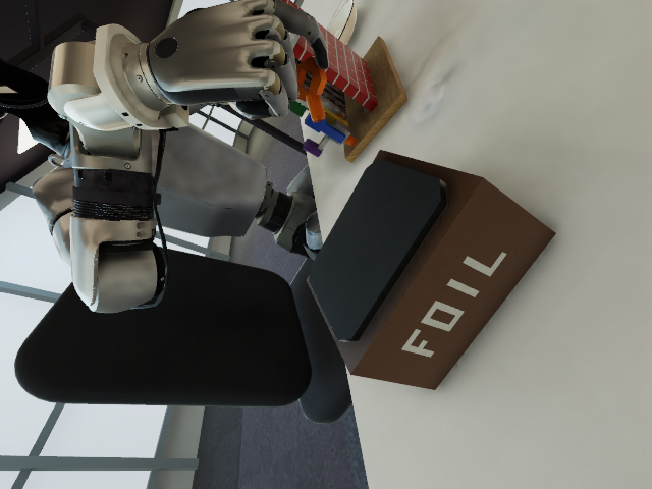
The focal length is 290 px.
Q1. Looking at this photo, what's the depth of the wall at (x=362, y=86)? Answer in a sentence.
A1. The camera is 41.2 cm from the wall at (x=362, y=86).

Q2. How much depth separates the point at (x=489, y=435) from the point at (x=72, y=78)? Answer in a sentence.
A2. The point at (x=72, y=78) is 3.1 cm farther back.

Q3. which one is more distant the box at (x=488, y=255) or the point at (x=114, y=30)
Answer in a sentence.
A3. It's the point at (x=114, y=30).

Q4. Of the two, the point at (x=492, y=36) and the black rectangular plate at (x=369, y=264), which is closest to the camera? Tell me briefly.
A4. the black rectangular plate at (x=369, y=264)

